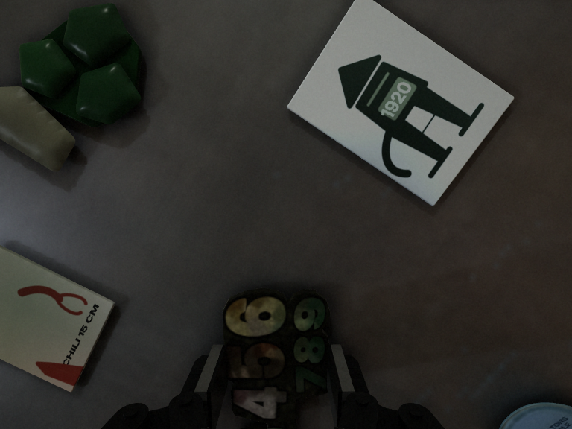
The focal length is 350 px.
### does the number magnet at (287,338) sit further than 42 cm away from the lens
No

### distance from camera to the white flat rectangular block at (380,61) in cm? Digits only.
14.9

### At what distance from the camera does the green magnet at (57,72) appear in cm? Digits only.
14.6

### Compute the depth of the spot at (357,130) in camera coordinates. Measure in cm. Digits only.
15.4

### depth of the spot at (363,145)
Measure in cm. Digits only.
15.5

